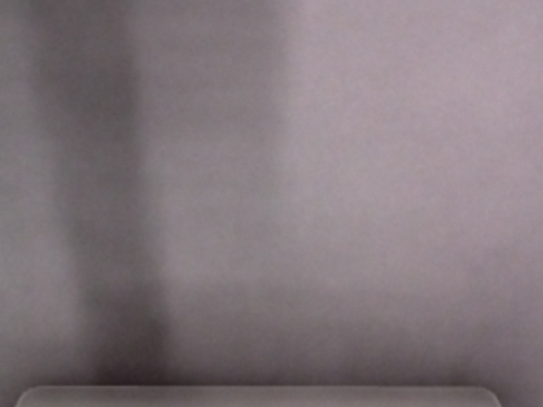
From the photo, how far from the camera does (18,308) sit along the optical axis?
9.5 centimetres

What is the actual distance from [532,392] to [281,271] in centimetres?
5.2

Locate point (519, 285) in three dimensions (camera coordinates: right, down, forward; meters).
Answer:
(0.040, 0.013, 0.091)

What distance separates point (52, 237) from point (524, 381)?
0.084 m

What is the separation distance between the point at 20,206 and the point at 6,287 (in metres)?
0.015

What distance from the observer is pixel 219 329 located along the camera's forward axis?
0.313 ft

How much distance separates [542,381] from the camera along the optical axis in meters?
0.098

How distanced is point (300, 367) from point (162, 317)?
0.084 feet

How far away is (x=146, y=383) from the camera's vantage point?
10.0cm

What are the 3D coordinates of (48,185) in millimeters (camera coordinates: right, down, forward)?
(-34, -3, 86)

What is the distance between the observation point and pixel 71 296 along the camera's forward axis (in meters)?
0.094

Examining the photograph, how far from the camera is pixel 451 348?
0.096 m

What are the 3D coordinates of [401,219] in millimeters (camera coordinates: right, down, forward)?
(20, 3, 87)

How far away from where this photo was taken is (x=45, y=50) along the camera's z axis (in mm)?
79

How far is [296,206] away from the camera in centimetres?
8.6

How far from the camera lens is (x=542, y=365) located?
97mm

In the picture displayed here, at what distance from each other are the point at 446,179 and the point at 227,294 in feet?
0.129
